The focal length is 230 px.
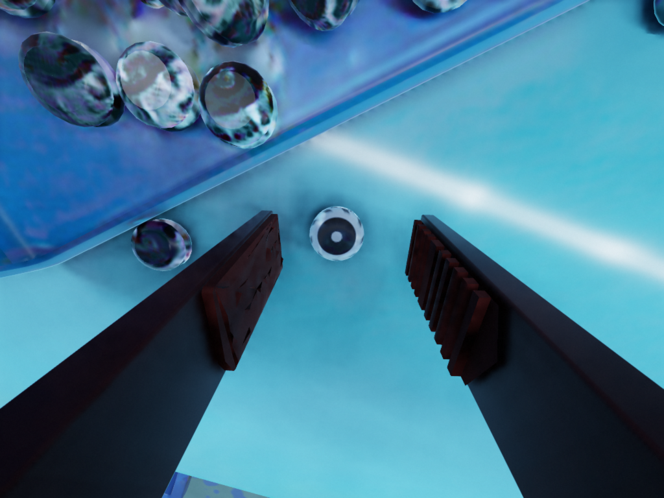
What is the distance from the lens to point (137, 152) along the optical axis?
0.083 meters

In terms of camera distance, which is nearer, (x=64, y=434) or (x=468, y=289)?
(x=64, y=434)

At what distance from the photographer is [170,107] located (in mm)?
68

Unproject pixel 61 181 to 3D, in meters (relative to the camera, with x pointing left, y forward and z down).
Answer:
(0.101, 0.086, -0.025)

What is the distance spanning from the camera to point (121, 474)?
0.026 metres

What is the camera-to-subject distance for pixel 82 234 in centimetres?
9.1

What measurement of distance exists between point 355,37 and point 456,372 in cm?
9.5

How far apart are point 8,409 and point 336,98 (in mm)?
89

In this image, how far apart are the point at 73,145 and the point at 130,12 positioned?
4.8cm

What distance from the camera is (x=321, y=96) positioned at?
76 mm

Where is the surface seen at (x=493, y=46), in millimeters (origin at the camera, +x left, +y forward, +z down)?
(-56, 80, -70)

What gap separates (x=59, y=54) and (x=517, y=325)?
121mm

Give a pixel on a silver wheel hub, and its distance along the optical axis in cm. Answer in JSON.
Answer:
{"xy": [331, 229], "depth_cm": 9.2}

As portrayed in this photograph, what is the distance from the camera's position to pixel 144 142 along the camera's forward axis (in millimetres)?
82

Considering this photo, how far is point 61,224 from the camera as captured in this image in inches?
3.56

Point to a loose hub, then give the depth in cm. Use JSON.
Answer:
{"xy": [235, 100], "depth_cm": 6.6}

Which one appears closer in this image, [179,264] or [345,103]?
[345,103]

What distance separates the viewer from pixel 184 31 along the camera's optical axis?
7.3cm

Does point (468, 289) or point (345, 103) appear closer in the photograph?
point (468, 289)
